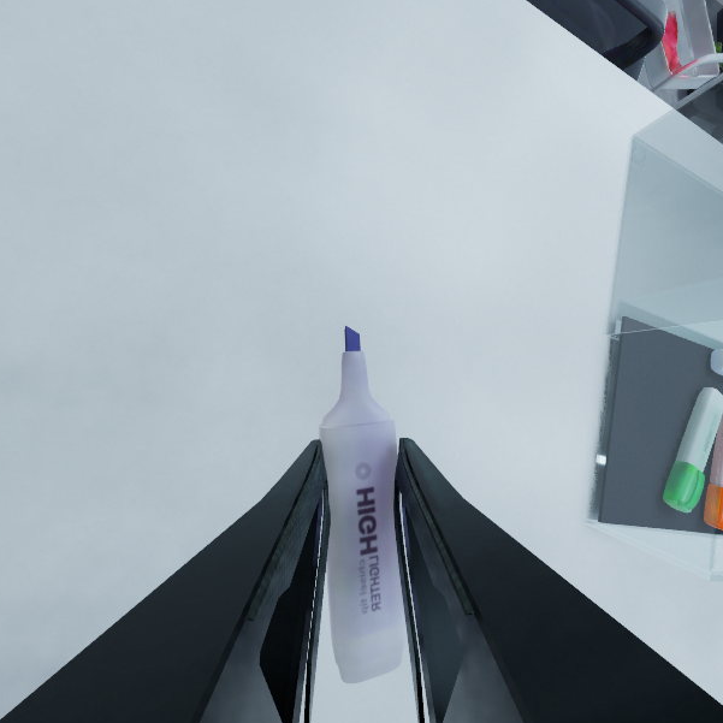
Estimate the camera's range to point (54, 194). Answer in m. Approx. 0.173 metres.
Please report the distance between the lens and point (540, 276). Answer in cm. Approx. 26.5 centimetres.
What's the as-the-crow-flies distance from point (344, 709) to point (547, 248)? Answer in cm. Approx. 36.5 centimetres.
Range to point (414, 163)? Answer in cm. Approx. 23.5 centimetres.
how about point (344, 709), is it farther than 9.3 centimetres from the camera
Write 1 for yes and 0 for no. 1
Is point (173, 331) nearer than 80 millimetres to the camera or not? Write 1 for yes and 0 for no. 0
